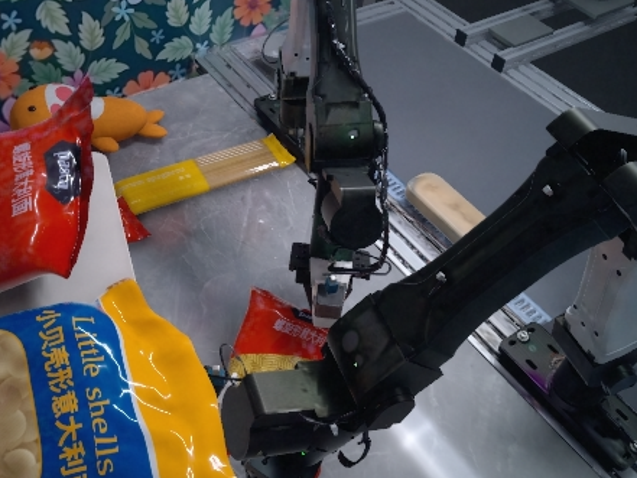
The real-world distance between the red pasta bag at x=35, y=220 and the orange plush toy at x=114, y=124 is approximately 67.3 cm.
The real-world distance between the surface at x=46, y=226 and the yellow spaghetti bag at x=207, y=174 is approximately 61.9 cm.
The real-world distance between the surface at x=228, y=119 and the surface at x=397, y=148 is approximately 30.6 cm.
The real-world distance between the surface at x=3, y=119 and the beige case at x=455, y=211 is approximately 80.2 cm.
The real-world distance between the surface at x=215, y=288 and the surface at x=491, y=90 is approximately 72.2 cm.
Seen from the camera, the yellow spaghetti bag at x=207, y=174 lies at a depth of 100.9 cm.
